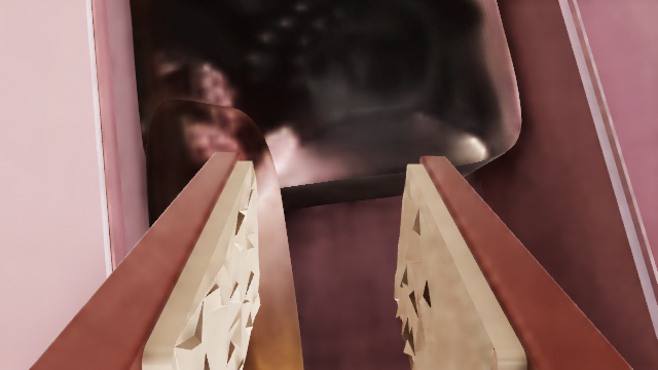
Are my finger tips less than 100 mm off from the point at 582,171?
yes
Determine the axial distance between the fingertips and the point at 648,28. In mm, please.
29
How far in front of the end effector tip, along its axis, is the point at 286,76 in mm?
44
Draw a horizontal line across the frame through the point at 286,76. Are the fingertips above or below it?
below
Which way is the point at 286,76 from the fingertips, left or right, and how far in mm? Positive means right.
-9
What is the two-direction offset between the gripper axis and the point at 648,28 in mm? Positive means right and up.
[59, 26]
